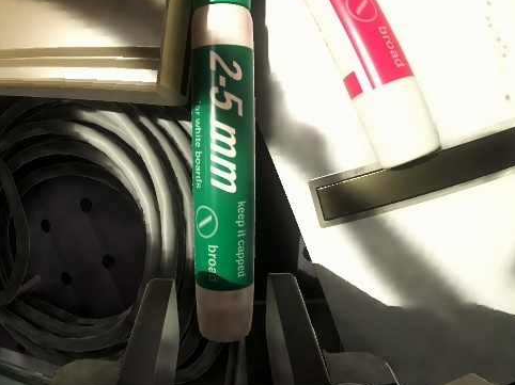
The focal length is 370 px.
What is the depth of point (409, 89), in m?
0.072
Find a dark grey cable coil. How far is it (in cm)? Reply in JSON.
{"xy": [37, 118], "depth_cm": 13.9}
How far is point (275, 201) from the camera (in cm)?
12.6
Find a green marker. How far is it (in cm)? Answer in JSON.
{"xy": [231, 64], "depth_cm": 9.1}
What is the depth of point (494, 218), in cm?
7.7
